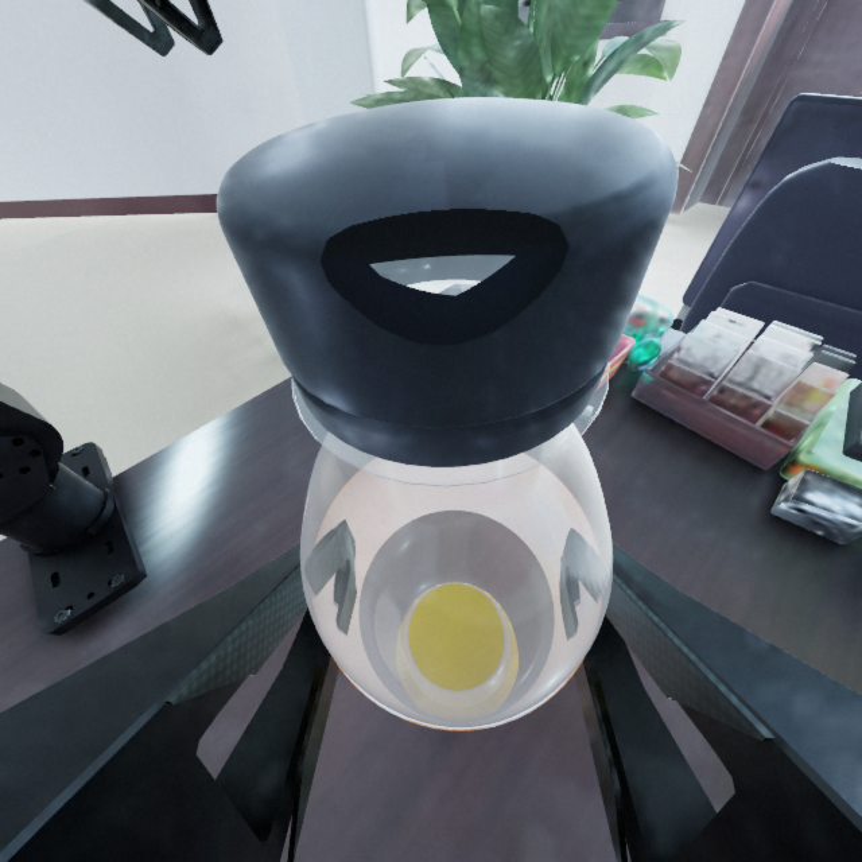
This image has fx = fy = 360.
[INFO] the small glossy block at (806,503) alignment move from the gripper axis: right 300 mm; down 124 mm
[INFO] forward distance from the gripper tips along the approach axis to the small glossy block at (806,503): 184 mm
